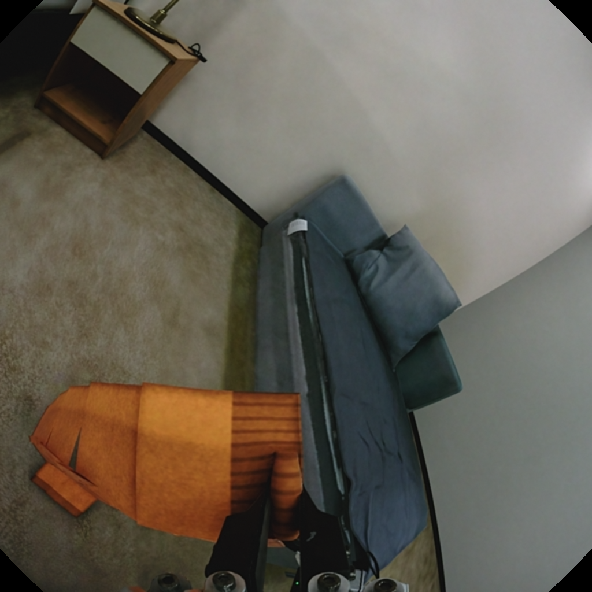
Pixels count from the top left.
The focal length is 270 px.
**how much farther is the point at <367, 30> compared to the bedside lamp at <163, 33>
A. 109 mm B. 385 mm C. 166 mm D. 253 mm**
D

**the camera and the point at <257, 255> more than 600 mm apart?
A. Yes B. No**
A

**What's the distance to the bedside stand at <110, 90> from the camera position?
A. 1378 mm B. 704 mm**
B

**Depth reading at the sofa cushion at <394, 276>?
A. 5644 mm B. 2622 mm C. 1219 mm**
C

